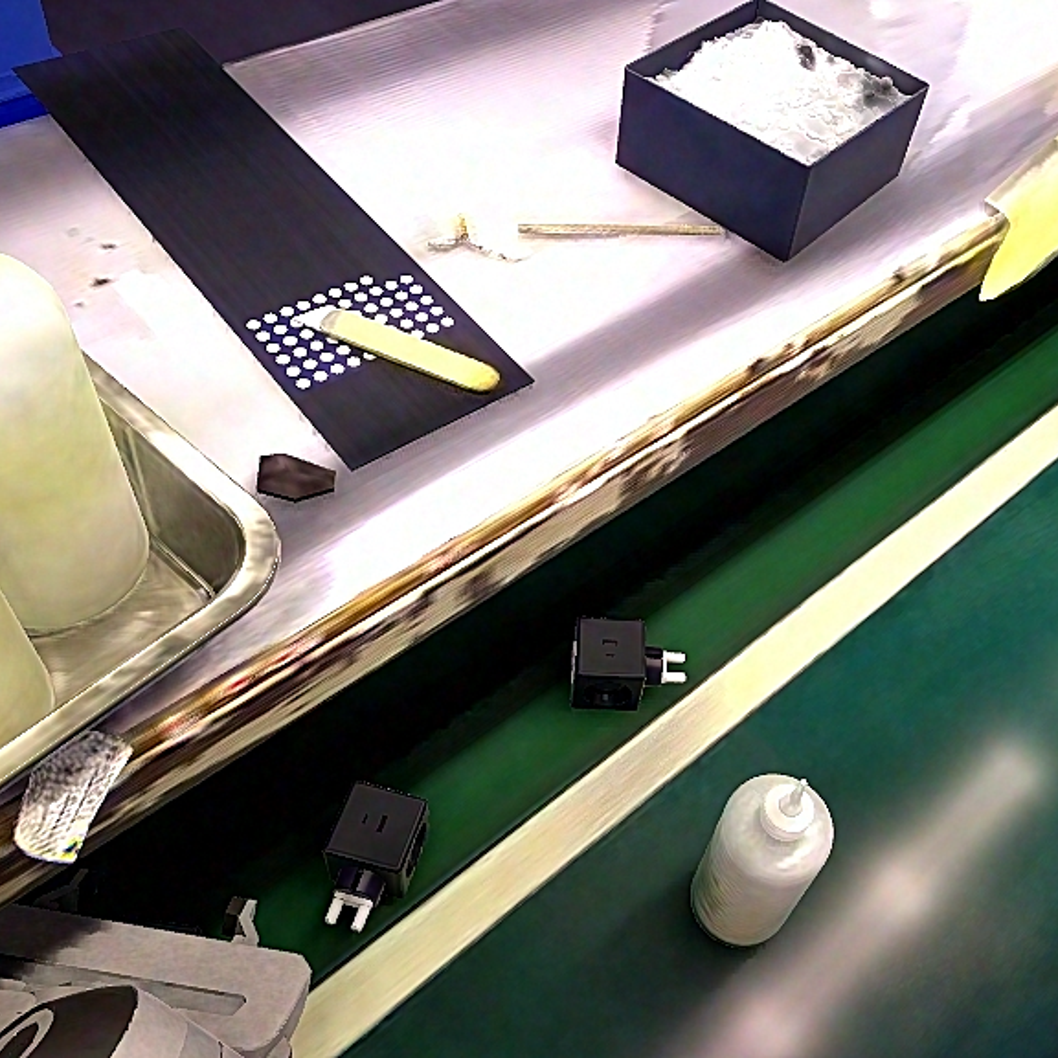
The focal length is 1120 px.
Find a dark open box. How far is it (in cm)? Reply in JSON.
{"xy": [739, 179], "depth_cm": 67.5}
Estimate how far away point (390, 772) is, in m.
0.88
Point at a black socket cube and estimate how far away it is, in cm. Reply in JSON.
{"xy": [375, 862], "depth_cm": 77.8}
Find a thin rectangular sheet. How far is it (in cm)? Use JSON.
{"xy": [292, 239], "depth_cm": 63.7}
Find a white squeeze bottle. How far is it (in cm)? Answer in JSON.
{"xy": [763, 893], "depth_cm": 74.7}
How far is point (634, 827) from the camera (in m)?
0.89
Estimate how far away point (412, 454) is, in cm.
55.9
